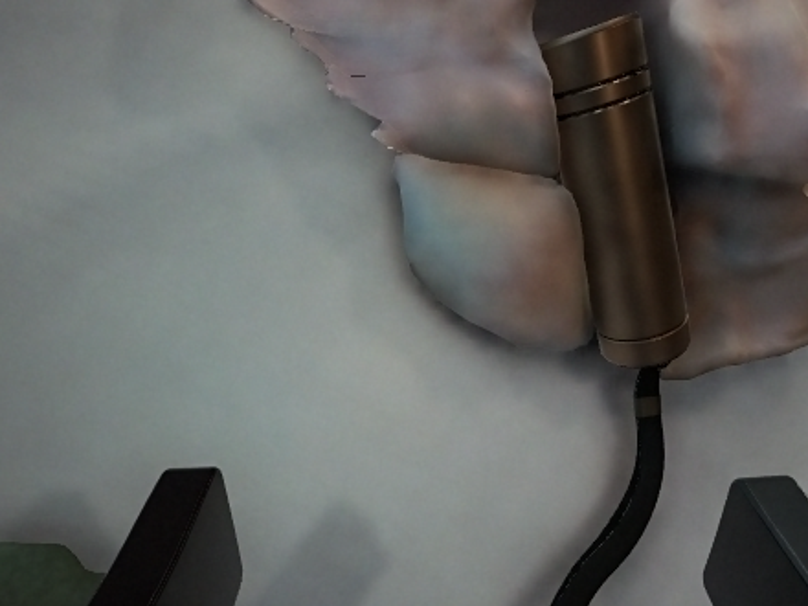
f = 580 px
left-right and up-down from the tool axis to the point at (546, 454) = 2.5 cm right, 4.8 cm down
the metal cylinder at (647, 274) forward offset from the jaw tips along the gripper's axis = 7.4 cm
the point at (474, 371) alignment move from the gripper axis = 0.4 cm right, 2.4 cm down
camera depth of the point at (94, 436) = 12.4 cm
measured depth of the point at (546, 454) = 16.9 cm
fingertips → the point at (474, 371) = 7.9 cm
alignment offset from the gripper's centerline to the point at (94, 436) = 8.0 cm left, 1.6 cm down
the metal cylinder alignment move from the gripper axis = 4.8 cm right, 0.6 cm up
